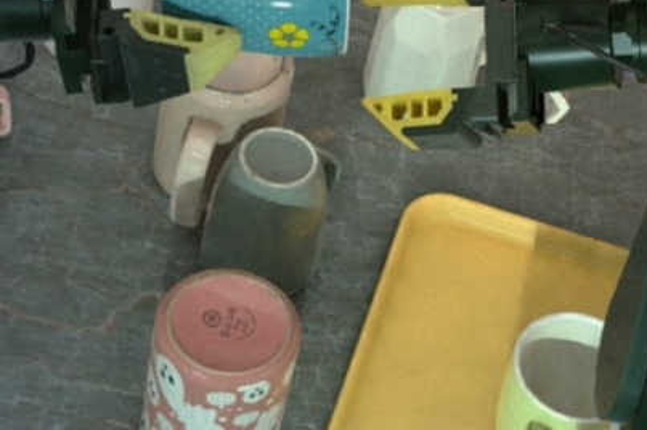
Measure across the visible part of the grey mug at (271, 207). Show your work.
Actual size ≈ 7.7 cm
Edge pixels: (211, 193), (325, 221)
Size in pixels = √((325 - 211)² + (221 - 193)²) = 117 px
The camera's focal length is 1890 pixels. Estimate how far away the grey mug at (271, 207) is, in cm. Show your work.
Depth = focal length · actual size / size in pixels = 1890 · 7.7 / 117 = 124.4 cm
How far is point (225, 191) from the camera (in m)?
1.232
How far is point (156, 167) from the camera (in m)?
1.321
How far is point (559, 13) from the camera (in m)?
1.028
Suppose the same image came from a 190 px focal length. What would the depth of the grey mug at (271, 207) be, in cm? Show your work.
Depth = focal length · actual size / size in pixels = 190 · 7.7 / 117 = 12.5 cm
